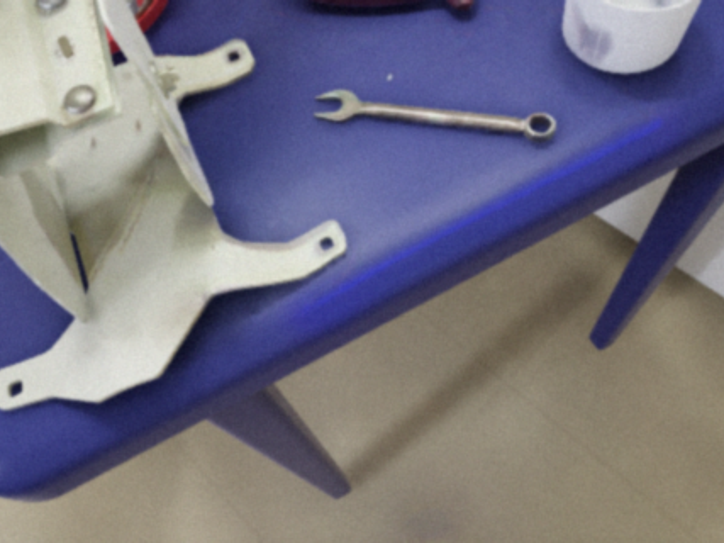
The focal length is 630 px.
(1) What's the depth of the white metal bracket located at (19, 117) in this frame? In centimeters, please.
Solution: 22
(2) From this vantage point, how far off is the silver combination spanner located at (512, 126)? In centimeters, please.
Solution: 33
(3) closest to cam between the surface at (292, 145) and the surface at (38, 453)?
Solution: surface at (38, 453)
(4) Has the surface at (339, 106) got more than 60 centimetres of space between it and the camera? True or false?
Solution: false
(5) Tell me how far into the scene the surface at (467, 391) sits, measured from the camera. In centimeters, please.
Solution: 99
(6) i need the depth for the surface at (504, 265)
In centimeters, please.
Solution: 108
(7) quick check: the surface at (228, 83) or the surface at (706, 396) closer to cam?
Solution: surface at (228, 83)
